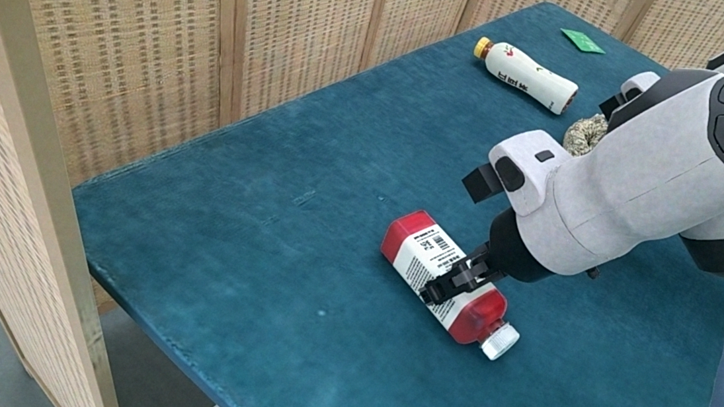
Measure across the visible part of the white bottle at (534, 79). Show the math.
Real size ≈ 20.5 cm
Edge pixels: (483, 48), (571, 102)
Apparent size = √((571 - 483)² + (102 - 48)²) = 103 px
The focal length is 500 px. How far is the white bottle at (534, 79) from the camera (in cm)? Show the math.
Depth = focal length × real size / apparent size = 500 × 20.5 / 103 = 99.5 cm
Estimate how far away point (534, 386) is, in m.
0.56
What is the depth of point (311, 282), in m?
0.56
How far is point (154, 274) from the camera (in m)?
0.51
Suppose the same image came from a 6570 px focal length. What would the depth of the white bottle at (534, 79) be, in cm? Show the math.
Depth = focal length × real size / apparent size = 6570 × 20.5 / 103 = 1307.6 cm
